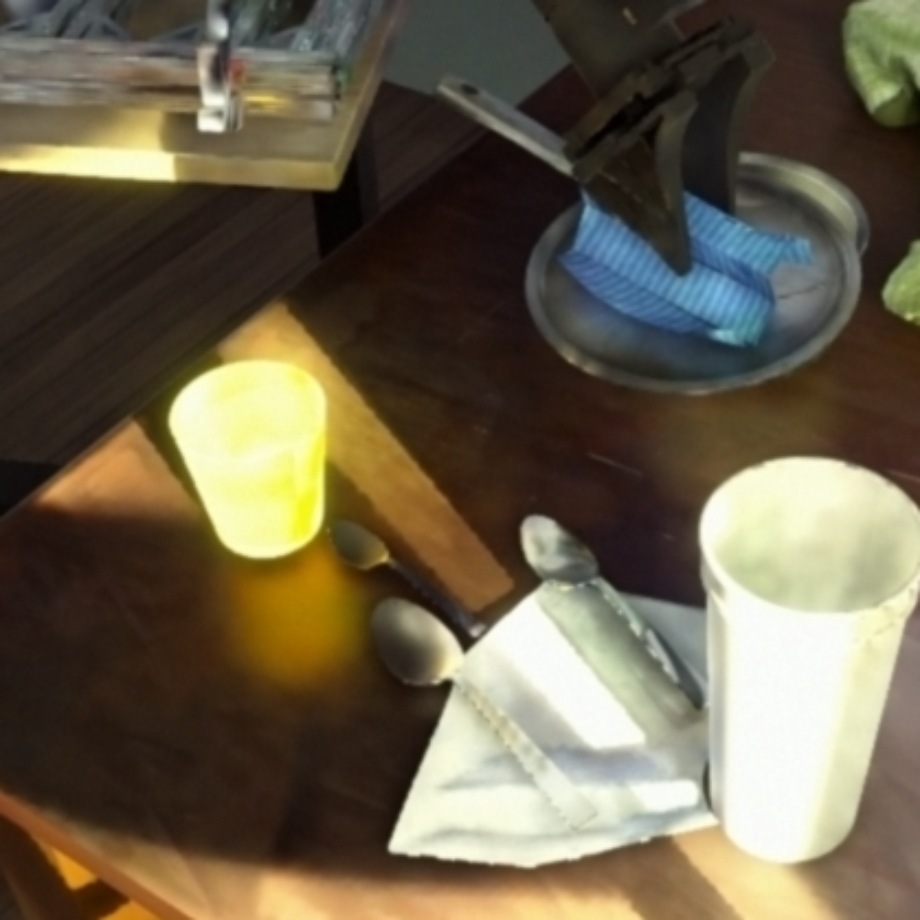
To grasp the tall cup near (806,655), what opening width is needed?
76 mm
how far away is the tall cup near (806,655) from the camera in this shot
632 mm
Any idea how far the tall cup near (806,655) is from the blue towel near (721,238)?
325 mm
